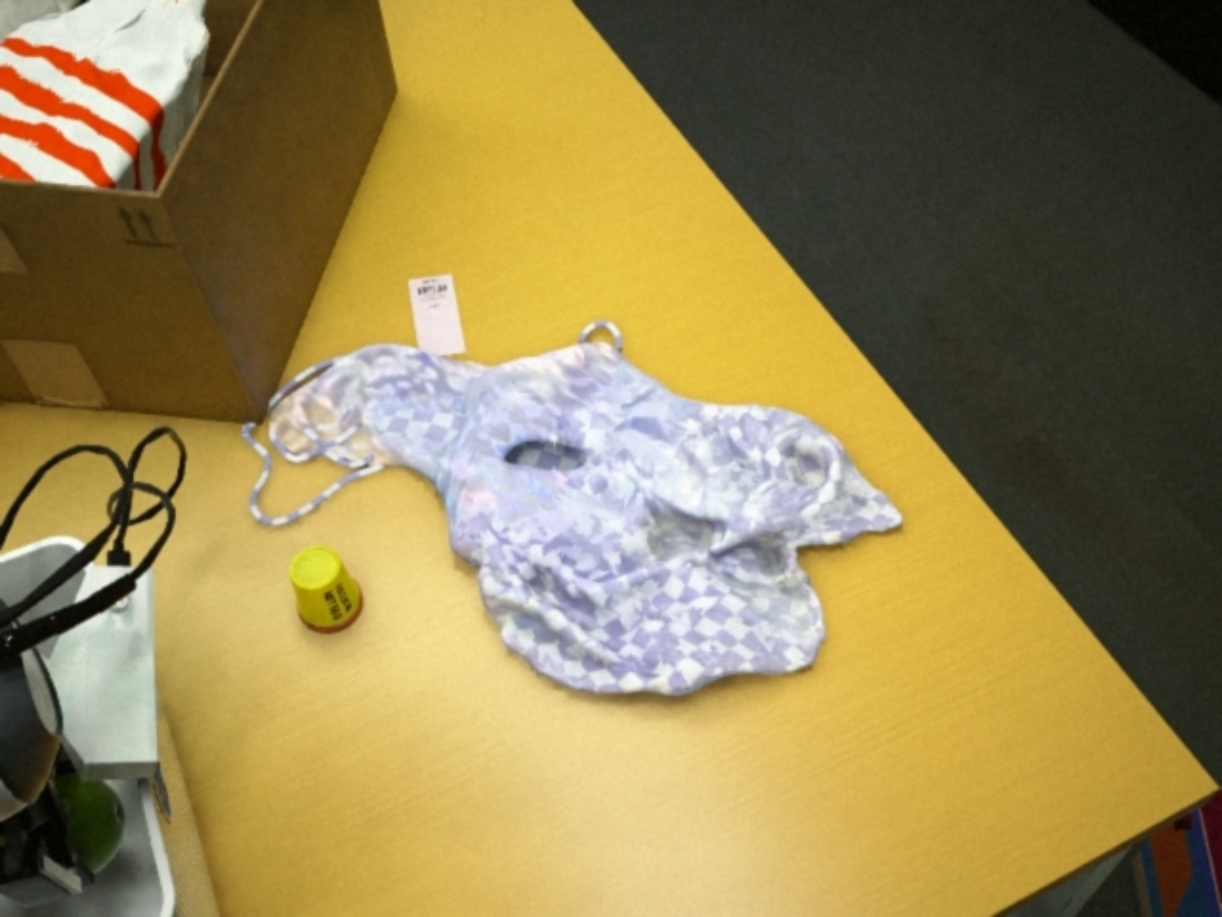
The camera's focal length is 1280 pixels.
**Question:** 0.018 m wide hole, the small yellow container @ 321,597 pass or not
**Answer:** No.

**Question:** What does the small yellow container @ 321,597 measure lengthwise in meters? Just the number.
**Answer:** 0.062

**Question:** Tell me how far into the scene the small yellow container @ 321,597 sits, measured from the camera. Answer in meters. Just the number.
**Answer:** 0.941

